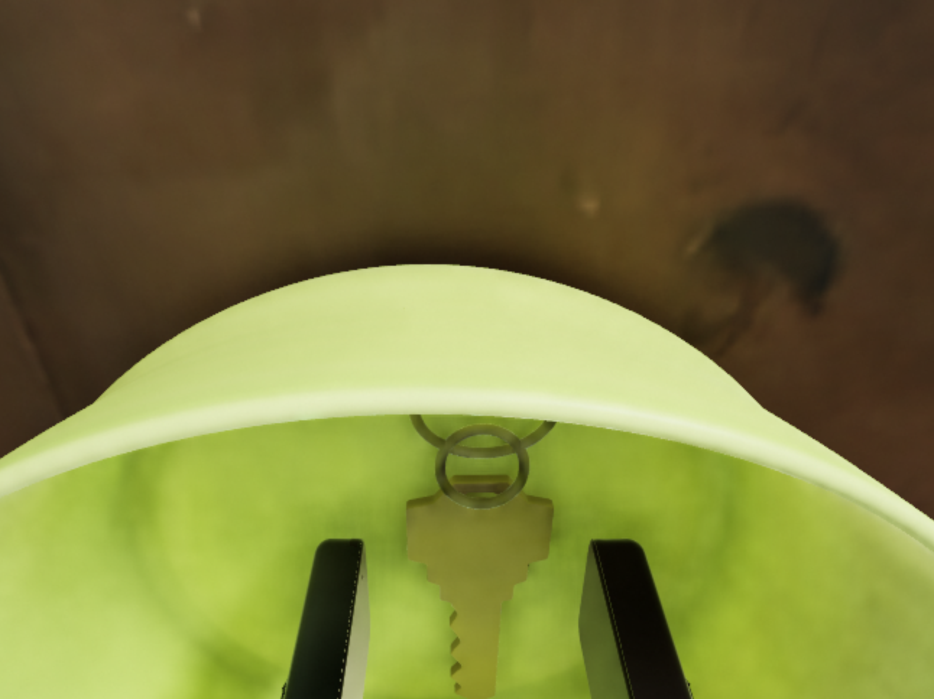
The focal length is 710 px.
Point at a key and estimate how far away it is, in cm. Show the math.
Location: (512, 537)
Edges: (408, 556), (539, 561)
Size in the image = sqrt((539 - 408)^2 + (561 - 556)^2) = 131 px
Physical size: about 2.0 cm
Depth = focal length * physical size / size in the image = 710 * 2.0 / 131 = 10.8 cm
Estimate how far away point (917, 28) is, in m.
0.076
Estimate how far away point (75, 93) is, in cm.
7.8
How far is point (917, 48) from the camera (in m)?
0.077
